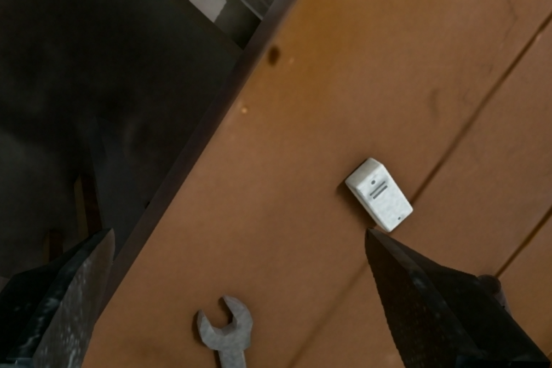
<question>Relative to my fingertips, how far to the side is the grey spanner?</question>
<answer>It comes to 0.5 centimetres right.</answer>
<question>Does the TCP fall short of the grey spanner after 16 centimetres along its heading? (Y/N)</question>
<answer>N</answer>
<question>For alignment with the small rectangular box, is a rightward move of the end effector required? (Y/N)</question>
<answer>Y</answer>
<question>Need to align with the point at (225, 332): what's my horizontal and vertical correction?</question>
<answer>About 0.4 centimetres left and 12.9 centimetres down.</answer>
<question>From the tips of the fingers, how far is it to the point at (377, 212)?</question>
<answer>The gap is 16.6 centimetres.</answer>
<question>Quick one: fingertip distance to the point at (406, 209)?</question>
<answer>approx 18.4 centimetres</answer>
